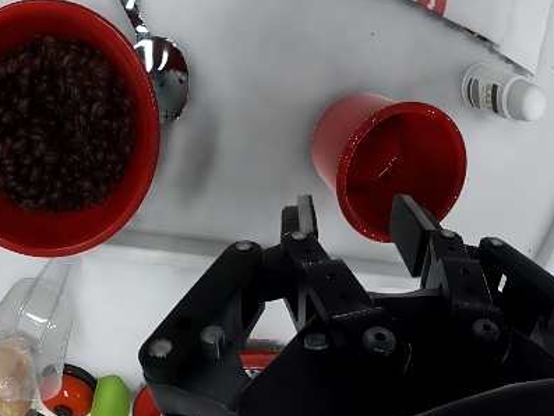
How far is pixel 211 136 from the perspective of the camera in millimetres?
259

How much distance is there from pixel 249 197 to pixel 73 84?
0.507 ft

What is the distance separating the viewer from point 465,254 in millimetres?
111

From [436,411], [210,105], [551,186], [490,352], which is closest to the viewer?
[436,411]

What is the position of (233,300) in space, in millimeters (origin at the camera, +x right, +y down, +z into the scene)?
(-12, 26, 100)

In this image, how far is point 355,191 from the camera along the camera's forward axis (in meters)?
0.29

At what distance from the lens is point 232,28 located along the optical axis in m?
0.23

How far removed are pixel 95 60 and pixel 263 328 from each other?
0.924ft

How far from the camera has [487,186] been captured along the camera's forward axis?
0.33 m

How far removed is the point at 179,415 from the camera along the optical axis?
0.265ft

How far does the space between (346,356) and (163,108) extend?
203 mm

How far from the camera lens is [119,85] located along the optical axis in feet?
0.67

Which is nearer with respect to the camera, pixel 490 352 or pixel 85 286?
pixel 490 352

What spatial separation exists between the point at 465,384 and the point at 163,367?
6.7cm

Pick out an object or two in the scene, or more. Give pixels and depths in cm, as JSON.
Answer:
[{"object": "red-handled spoon", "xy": [175, 85], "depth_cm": 22.8}, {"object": "clear measuring cup", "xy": [0, 348], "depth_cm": 24.4}, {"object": "red bowl", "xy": [71, 226], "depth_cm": 22.4}, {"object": "red mug", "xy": [413, 141], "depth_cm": 26.9}]

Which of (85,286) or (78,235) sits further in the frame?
(85,286)

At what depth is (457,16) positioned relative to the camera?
0.24m

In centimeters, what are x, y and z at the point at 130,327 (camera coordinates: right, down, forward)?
(-14.2, 11.3, 32.1)
